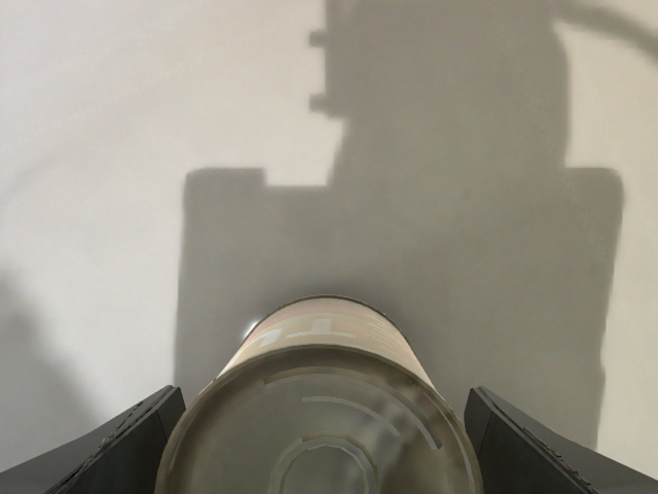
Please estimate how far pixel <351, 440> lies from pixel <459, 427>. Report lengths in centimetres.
1.8 cm.
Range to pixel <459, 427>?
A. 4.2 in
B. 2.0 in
A
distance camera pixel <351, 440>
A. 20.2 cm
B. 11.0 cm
B
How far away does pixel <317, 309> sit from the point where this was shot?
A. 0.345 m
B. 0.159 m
B
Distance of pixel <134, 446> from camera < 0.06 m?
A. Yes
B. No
B
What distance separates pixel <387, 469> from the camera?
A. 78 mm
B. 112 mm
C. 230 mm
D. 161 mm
B
